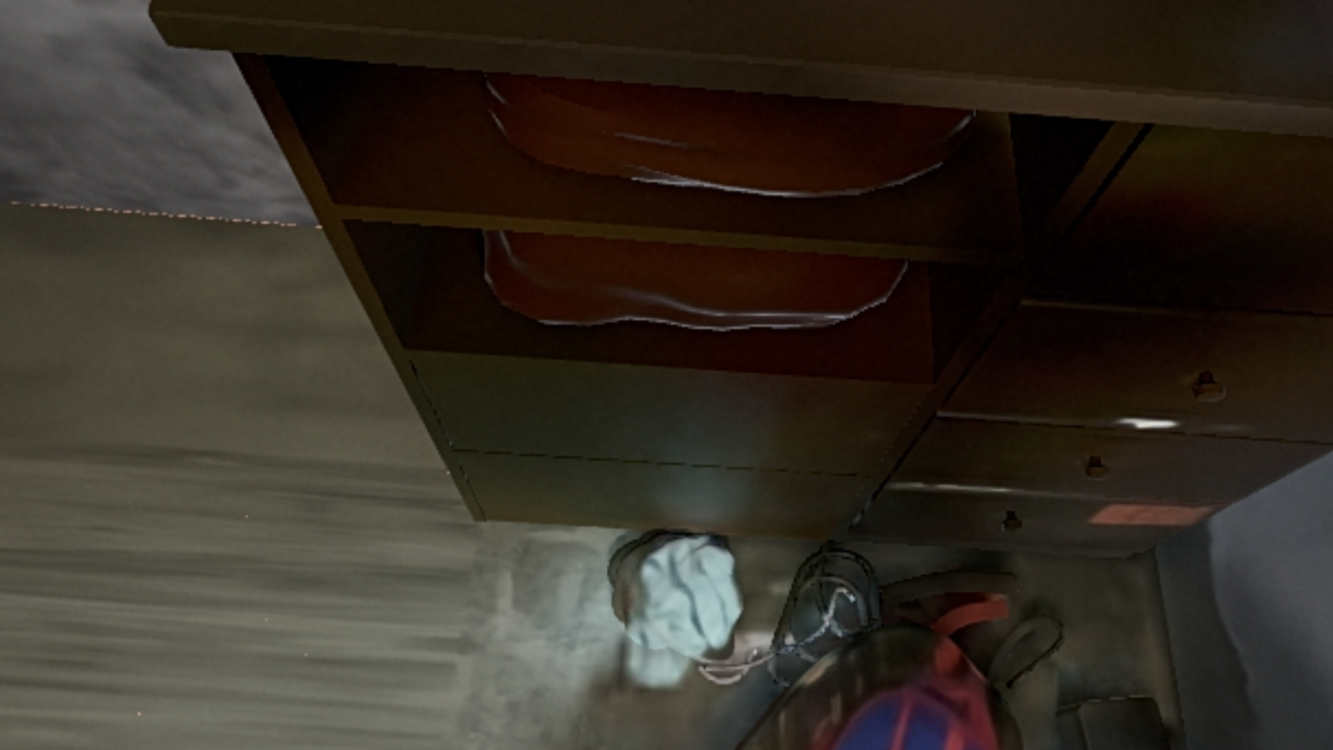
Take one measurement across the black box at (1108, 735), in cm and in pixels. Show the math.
Real size ≈ 12.9 cm
Edges: (1061, 741), (1164, 729)
Size in pixels = √((1164 - 1061)² + (741 - 729)²) = 104 px
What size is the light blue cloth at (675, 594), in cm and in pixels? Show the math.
Real size ≈ 18.2 cm
Edges: (611, 586), (742, 603)
Size in pixels = √((742 - 611)² + (603 - 586)²) = 132 px
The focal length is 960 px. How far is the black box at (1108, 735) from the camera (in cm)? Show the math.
Depth = focal length × real size / size in pixels = 960 × 12.9 / 104 = 119.1 cm
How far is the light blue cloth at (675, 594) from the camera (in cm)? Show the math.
Depth = focal length × real size / size in pixels = 960 × 18.2 / 132 = 132.4 cm
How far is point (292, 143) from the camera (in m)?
0.62
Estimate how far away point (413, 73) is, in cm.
74.1
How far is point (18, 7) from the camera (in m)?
1.19
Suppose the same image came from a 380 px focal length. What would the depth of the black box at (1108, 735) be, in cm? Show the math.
Depth = focal length × real size / size in pixels = 380 × 12.9 / 104 = 47.1 cm
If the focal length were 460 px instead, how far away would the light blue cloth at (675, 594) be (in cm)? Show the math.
Depth = focal length × real size / size in pixels = 460 × 18.2 / 132 = 63.4 cm
